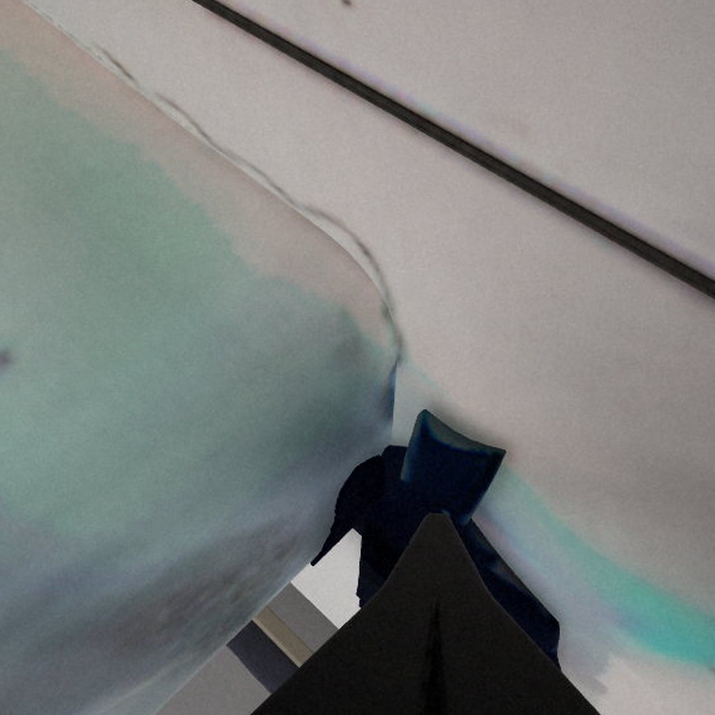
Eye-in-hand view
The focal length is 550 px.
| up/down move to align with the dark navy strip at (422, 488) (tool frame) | down 1.3 cm |
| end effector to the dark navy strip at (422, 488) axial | 3.3 cm |
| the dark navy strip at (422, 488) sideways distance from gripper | left 0.4 cm |
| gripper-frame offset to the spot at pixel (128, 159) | left 6.9 cm, then up 6.8 cm, then forward 4.2 cm |
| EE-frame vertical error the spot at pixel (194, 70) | up 8.4 cm |
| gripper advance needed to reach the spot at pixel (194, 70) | 4.2 cm |
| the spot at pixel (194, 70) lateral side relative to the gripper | left |
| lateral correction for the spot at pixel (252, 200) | left 4.1 cm |
